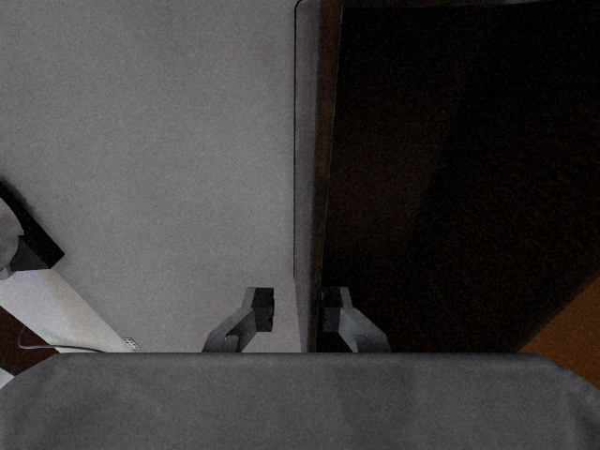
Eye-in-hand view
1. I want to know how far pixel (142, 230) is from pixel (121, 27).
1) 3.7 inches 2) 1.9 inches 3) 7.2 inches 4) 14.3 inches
3
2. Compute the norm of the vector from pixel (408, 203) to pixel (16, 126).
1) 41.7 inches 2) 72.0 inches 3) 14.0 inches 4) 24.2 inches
3
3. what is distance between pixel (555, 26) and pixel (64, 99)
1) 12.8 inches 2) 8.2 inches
1
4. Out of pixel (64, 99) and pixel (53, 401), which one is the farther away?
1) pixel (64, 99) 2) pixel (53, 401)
1
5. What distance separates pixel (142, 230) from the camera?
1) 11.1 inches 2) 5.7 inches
1
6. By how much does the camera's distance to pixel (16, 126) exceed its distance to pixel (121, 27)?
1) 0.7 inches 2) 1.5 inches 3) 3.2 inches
2
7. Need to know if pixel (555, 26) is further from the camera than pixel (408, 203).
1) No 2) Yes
1
